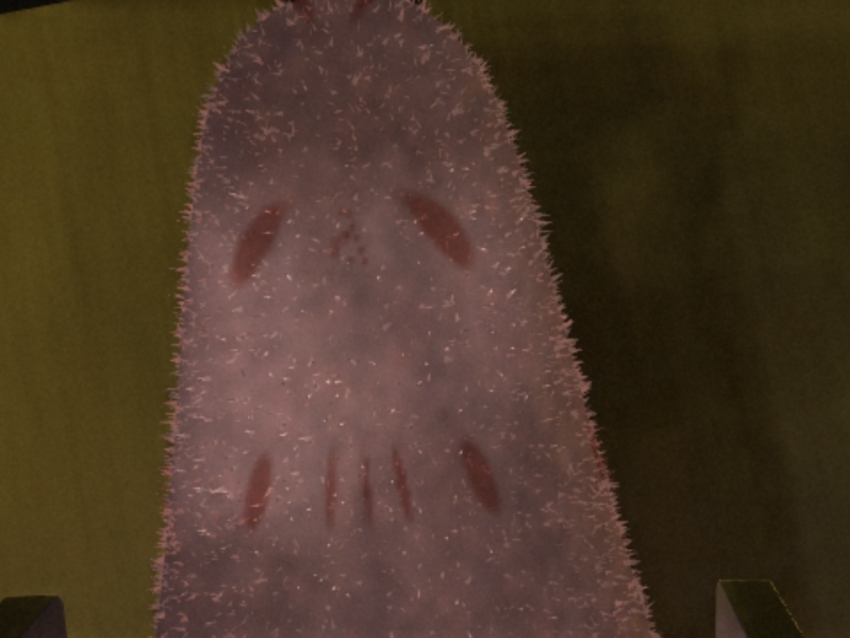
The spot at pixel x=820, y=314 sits 0.153 meters from the gripper's fingertips.
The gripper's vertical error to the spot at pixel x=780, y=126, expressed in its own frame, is 0.063 meters up.
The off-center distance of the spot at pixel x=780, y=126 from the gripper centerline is 0.085 meters to the right.
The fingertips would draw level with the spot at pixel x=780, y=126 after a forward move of 0.133 meters.
